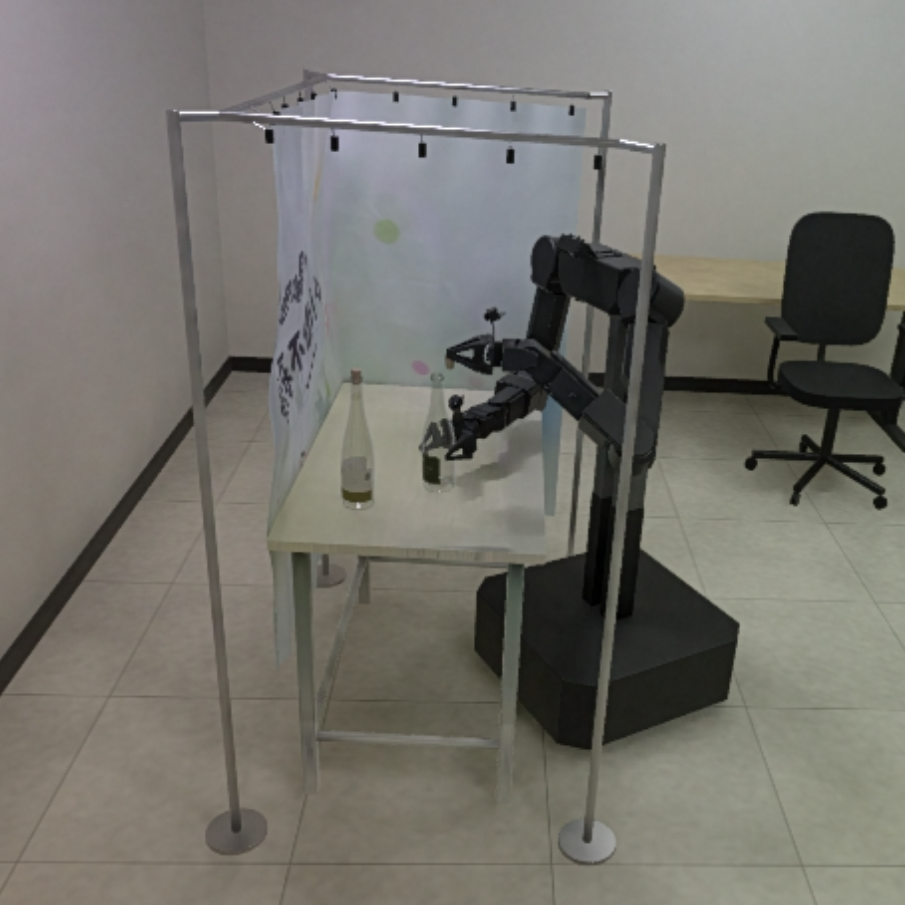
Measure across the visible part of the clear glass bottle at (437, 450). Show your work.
Real size ≈ 28.9 cm
Edge pixels: (434, 373), (440, 492)
Size in the image = √((440 - 434)² + (492 - 373)²) = 119 px
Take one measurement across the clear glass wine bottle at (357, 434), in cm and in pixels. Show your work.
Real size ≈ 30.6 cm
Edge pixels: (357, 378), (357, 509)
Size in the image = 509 - 378 = 131 px
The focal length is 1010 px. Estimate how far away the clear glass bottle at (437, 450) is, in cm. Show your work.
Distance from the camera = focal length × real size / size in the image = 1010 × 28.9 / 119 = 245.3 cm
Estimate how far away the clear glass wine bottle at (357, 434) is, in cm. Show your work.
Distance from the camera = focal length × real size / size in the image = 1010 × 30.6 / 131 = 235.9 cm
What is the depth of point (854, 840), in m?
2.50
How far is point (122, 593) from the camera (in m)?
3.27
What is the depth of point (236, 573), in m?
3.43
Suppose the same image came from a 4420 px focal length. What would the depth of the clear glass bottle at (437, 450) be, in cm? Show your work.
Distance from the camera = focal length × real size / size in the image = 4420 × 28.9 / 119 = 1073.4 cm
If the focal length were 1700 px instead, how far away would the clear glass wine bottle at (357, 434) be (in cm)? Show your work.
Distance from the camera = focal length × real size / size in the image = 1700 × 30.6 / 131 = 397.1 cm
